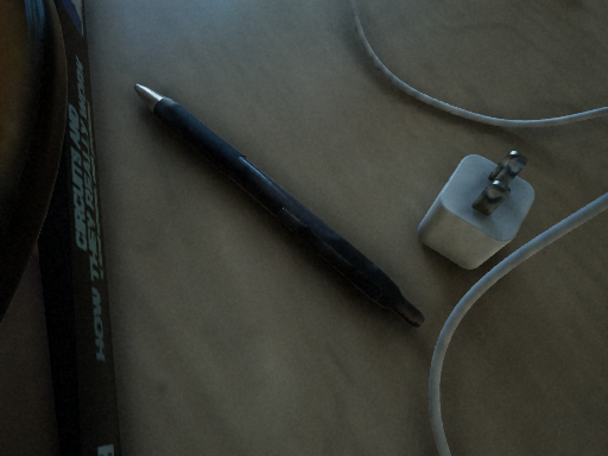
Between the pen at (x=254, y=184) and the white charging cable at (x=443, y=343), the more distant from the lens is the pen.
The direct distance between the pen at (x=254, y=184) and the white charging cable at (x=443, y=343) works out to 85 mm.
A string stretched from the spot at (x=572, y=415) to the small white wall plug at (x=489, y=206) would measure 75 mm.
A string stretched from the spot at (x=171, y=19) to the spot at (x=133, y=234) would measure 109 mm.
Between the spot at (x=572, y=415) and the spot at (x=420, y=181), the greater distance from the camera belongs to the spot at (x=420, y=181).
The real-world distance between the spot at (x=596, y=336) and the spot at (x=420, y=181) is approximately 83 mm.
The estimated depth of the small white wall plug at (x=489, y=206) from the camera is 134 mm.
